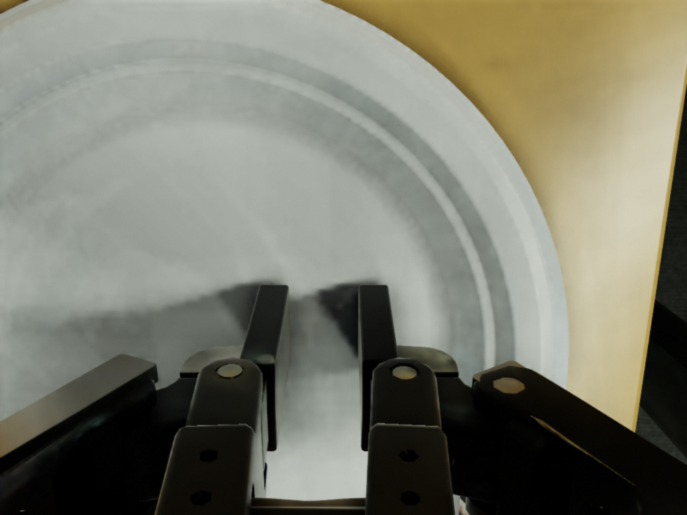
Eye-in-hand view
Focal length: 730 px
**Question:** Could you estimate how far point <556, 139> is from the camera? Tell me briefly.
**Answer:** I'd estimate 17.1 cm.

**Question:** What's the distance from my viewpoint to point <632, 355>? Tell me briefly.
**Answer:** 18.4 cm.

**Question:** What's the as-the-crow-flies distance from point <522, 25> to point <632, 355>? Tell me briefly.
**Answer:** The distance is about 8.6 cm.

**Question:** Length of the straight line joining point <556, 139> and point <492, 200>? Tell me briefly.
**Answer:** Just about 2.6 cm.

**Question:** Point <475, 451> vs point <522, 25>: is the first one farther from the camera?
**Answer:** no

